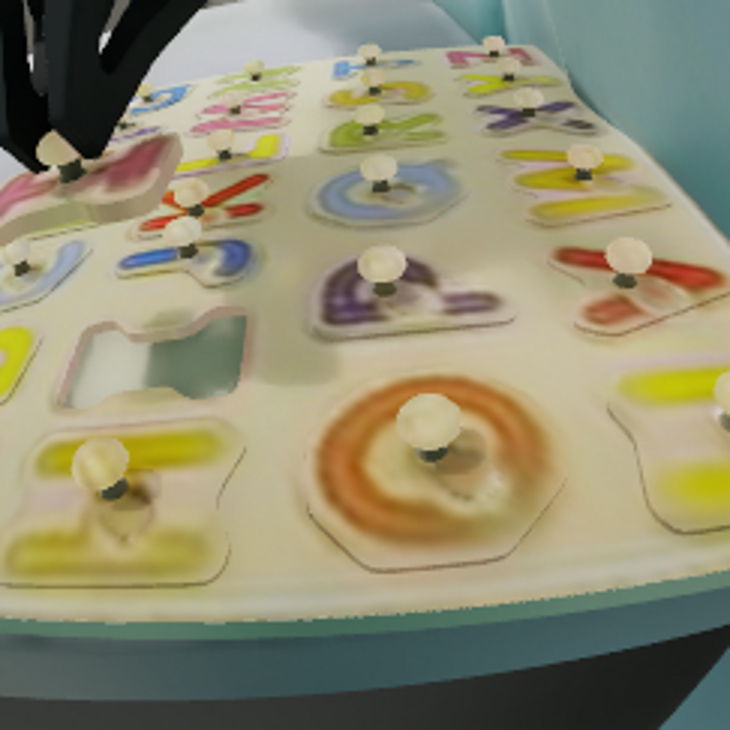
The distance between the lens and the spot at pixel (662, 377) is 4 inches.
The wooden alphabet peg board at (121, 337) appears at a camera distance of 6 inches.
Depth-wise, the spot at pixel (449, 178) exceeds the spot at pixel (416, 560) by 4 inches.
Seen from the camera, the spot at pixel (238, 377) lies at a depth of 5 inches.
